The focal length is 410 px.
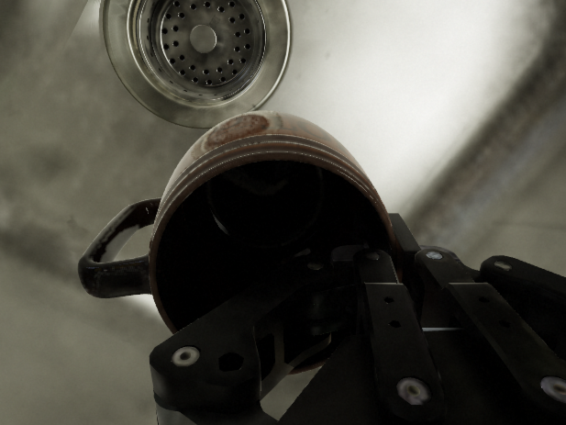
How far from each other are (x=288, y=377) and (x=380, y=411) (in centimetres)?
27.8

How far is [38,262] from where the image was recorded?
289 mm

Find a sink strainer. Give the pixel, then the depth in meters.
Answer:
(187, 16), 0.281 meters

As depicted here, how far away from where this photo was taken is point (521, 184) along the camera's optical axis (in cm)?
26.9

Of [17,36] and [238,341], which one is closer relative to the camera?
[238,341]

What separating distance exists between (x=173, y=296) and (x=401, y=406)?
0.11 m

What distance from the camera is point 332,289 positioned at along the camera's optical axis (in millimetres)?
118

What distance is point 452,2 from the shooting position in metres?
0.26

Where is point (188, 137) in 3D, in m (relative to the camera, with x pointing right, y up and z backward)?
(-0.065, 0.052, -0.283)

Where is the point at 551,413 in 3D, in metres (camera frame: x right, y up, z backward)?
(0.044, -0.033, -0.066)

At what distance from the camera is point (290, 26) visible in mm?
262

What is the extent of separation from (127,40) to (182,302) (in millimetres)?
183

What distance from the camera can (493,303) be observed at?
0.09m

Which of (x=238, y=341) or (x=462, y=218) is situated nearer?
(x=238, y=341)

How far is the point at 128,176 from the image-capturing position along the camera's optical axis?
0.29 m

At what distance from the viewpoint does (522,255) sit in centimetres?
23.9

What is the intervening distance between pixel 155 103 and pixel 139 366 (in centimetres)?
17.7

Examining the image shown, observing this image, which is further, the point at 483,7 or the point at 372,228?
the point at 483,7
